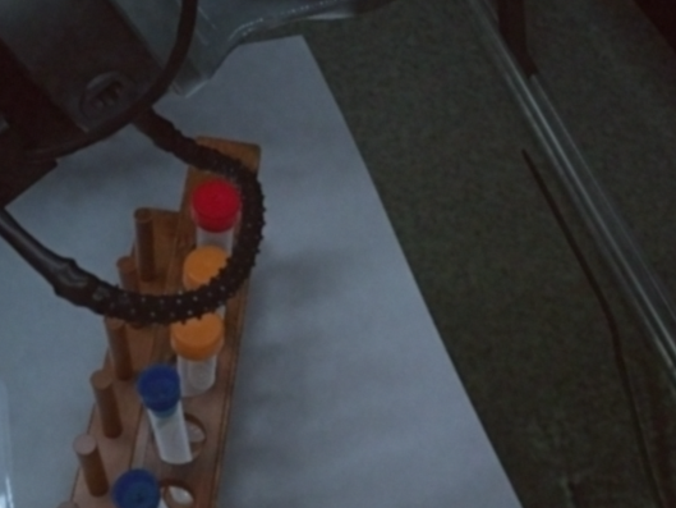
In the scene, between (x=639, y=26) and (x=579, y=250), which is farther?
(x=639, y=26)

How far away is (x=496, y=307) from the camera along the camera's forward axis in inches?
49.29

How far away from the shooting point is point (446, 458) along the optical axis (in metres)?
0.470

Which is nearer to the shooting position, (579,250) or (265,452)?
(265,452)

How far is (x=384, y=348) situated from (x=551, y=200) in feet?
3.060

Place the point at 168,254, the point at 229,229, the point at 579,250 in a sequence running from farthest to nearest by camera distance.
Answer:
the point at 579,250, the point at 168,254, the point at 229,229

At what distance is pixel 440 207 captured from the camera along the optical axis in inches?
52.71

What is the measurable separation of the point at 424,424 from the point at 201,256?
0.179 meters

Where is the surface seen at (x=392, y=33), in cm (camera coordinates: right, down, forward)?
(9.7, -38.8, 153.9)

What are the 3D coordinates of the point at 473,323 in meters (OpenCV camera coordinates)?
(0.193, 0.098, 1.232)

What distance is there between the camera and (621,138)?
4.863 ft

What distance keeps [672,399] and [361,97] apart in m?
0.680

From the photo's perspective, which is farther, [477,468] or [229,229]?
[477,468]

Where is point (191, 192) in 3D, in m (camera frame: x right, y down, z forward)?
(-0.073, -0.030, 0.439)

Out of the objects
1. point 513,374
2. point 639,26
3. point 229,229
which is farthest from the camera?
point 639,26

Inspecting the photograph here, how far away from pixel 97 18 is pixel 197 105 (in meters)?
0.407

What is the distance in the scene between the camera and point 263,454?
46.0 centimetres

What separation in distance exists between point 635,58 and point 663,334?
63.3 cm

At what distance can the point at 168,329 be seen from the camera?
1.301 feet

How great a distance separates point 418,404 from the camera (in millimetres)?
486

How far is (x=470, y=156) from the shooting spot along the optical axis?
140.7cm

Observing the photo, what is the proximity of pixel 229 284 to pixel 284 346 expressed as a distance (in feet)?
0.913

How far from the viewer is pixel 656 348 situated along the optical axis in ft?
4.020
